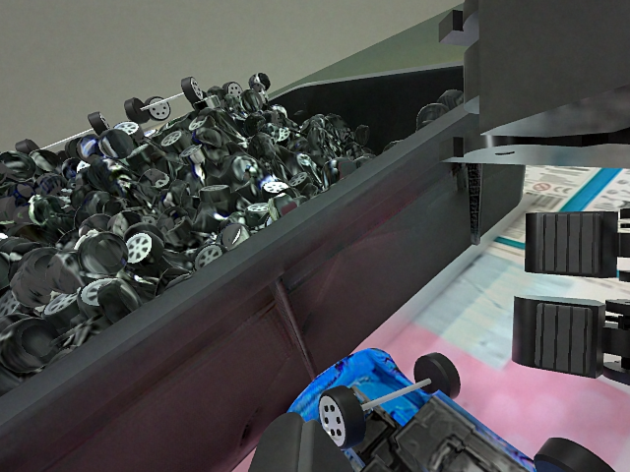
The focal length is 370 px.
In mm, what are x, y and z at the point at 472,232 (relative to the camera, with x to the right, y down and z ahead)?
(98, -2, 228)

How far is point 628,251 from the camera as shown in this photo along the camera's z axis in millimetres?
119

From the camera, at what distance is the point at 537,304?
0.395 ft

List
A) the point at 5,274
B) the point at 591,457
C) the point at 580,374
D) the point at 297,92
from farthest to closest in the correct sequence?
the point at 297,92
the point at 5,274
the point at 580,374
the point at 591,457

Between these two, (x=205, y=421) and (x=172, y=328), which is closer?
(x=172, y=328)

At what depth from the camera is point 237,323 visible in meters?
0.147

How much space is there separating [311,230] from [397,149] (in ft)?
0.199

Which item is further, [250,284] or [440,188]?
[440,188]

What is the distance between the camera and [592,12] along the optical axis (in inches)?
1.40

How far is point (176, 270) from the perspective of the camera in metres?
0.159

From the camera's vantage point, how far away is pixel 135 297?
0.161 metres

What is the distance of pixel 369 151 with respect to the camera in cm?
35.7

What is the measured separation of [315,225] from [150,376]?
7.8 centimetres

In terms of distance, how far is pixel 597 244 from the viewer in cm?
12.0

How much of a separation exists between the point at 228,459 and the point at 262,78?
0.996 ft

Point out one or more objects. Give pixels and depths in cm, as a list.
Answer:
- black wheel axle [346,426]: 12.1 cm

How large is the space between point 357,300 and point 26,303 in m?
0.150

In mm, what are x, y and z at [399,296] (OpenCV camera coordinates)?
(47, 34, 206)
